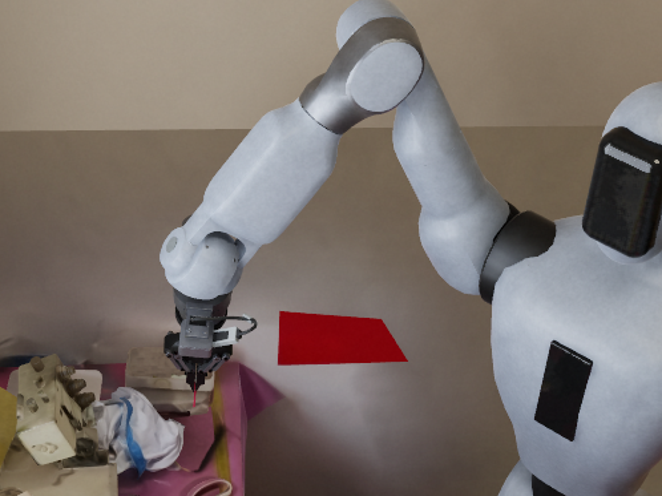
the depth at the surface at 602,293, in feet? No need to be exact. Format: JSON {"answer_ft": 6}
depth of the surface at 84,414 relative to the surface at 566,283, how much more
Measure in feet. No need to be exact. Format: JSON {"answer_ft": 1}
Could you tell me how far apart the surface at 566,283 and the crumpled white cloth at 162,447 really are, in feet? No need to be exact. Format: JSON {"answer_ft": 2}
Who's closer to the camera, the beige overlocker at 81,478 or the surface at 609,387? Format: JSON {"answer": "surface at 609,387"}
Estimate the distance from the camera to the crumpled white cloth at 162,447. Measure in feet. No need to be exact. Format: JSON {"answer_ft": 7}
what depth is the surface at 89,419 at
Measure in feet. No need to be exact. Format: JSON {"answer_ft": 7}
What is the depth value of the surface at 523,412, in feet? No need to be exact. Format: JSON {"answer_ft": 6}
